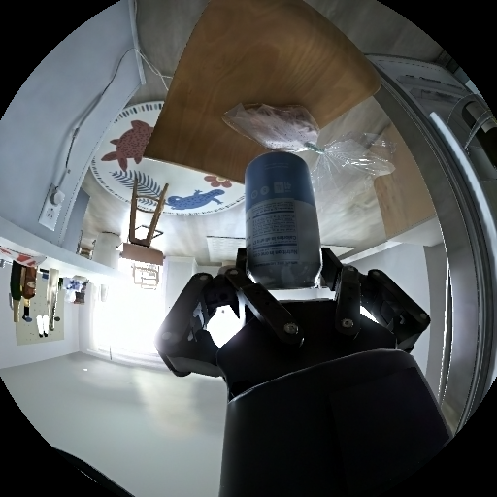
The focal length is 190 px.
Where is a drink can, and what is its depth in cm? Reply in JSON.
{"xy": [292, 249], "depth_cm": 13.2}
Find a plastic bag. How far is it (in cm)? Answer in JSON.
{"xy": [291, 128], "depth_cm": 31.2}
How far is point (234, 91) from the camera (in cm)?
30.0
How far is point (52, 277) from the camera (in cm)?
56.0
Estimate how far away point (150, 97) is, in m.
0.71
